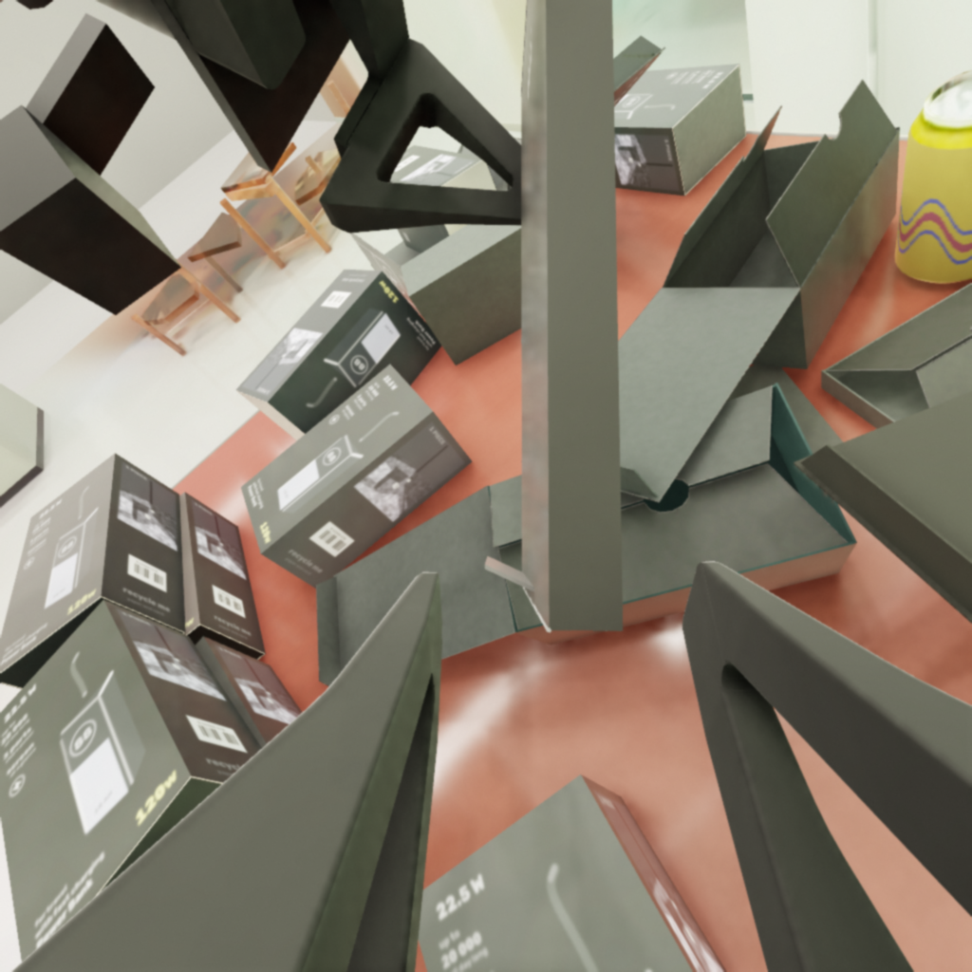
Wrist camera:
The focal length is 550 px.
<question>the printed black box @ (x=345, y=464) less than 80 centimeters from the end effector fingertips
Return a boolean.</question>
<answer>true</answer>
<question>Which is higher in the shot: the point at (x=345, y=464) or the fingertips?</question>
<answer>the point at (x=345, y=464)</answer>
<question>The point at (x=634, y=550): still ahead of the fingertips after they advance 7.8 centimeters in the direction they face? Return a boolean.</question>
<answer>true</answer>
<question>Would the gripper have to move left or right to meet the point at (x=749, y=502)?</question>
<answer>right</answer>
